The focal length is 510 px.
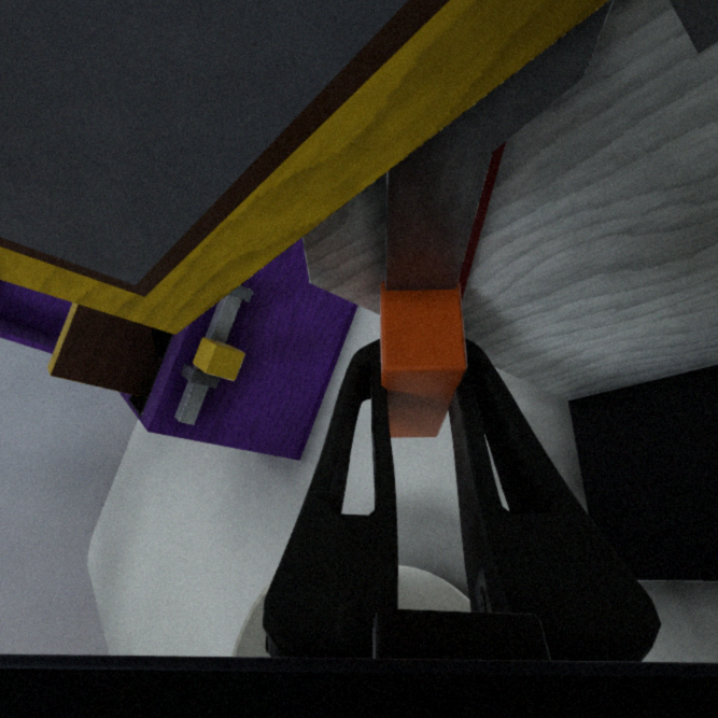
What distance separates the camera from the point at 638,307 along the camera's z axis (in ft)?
0.375

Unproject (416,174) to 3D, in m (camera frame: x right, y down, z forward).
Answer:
(0.008, -0.026, 0.071)

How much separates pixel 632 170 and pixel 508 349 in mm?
65

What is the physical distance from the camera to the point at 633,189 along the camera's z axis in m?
0.080

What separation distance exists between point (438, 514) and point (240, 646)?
9.5cm

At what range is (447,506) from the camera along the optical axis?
0.716ft

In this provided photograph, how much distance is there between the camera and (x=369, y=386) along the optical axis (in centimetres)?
11.8

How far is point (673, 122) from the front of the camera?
0.068 m

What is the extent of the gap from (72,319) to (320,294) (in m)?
0.124

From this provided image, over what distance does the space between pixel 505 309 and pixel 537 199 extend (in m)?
0.037

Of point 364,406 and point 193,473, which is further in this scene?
point 193,473

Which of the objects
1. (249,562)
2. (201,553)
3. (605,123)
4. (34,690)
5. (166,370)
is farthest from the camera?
(201,553)

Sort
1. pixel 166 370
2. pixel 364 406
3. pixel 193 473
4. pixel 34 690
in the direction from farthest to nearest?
pixel 193 473, pixel 364 406, pixel 166 370, pixel 34 690

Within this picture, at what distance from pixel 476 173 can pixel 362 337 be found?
22.4cm

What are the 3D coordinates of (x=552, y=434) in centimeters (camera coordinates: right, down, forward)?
(7.2, 2.8, 19.2)

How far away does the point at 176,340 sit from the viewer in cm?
25.3

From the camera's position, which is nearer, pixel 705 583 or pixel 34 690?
pixel 34 690

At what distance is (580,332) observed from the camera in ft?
0.414

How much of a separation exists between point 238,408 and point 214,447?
0.442 feet

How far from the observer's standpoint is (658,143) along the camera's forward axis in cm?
7.1

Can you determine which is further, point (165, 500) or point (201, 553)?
point (165, 500)

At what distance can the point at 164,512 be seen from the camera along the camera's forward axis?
0.427 meters

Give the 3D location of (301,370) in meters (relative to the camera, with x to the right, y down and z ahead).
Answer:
(-0.032, 0.006, 0.290)
